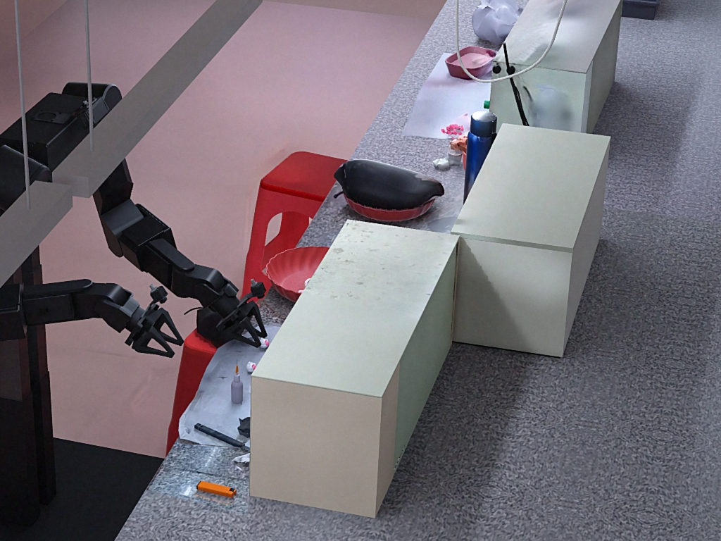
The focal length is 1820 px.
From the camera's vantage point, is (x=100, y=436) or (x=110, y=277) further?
(x=110, y=277)

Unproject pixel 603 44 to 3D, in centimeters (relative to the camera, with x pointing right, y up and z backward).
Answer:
(70.1, 65.2, -525.1)

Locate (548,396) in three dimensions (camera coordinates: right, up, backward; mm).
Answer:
(417, -278, -4020)

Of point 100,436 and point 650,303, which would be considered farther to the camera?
point 100,436

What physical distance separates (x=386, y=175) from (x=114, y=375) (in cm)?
116.2

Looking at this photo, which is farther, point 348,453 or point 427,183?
point 427,183

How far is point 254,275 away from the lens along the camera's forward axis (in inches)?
221.83

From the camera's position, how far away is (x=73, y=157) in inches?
113.24

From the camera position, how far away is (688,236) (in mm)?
4740

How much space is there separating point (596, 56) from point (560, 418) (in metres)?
1.538

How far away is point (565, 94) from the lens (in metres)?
5.015

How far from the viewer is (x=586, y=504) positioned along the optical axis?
12.008 feet

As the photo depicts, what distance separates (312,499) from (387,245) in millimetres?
671

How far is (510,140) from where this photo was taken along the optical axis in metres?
4.544

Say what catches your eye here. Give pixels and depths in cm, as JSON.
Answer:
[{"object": "red bowl", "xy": [396, 215], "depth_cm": 471.7}, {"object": "large beige box", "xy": [359, 394], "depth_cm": 347.3}]

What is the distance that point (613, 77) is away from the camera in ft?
18.543

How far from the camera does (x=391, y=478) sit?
12.140 feet

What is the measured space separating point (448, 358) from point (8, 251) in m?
1.729
